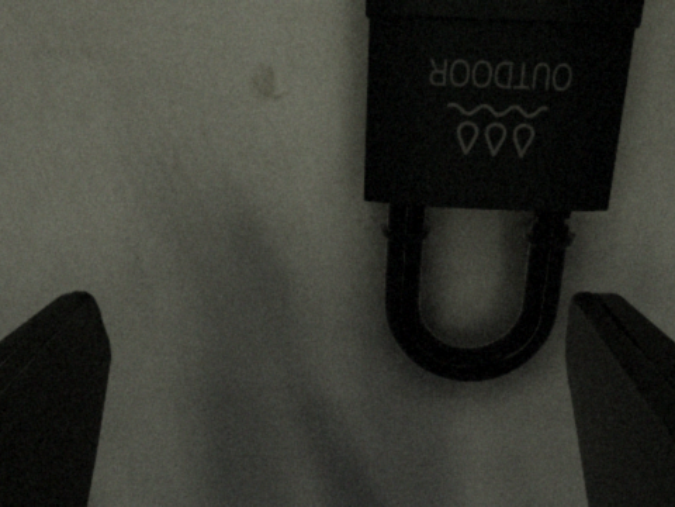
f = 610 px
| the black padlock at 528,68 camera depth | 4.8 inches |
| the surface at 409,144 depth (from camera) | 5.1 inches |
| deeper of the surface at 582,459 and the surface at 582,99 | the surface at 582,99 |
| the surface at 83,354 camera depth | 3.7 inches |
